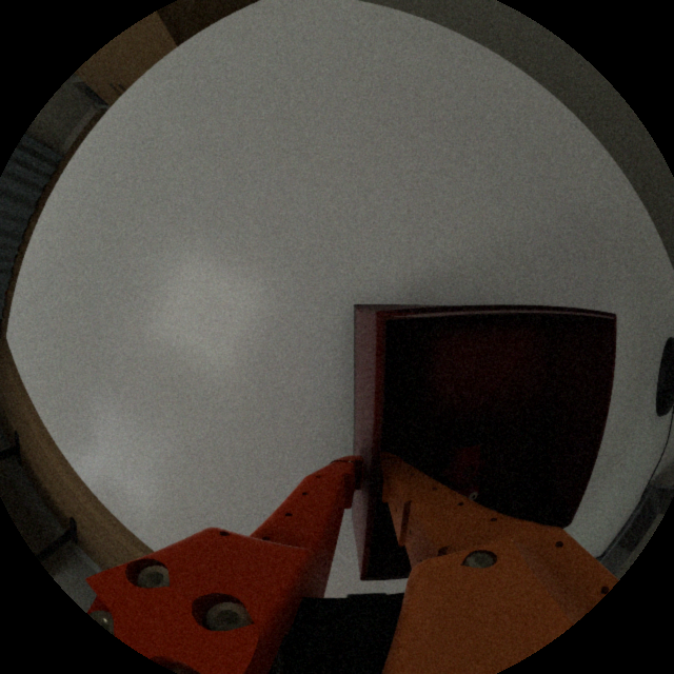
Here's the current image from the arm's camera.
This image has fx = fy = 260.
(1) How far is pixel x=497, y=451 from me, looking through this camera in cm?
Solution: approx. 12.0 cm
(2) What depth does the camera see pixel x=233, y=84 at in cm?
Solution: approx. 13.6 cm
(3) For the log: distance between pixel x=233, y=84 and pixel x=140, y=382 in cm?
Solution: approx. 26.1 cm
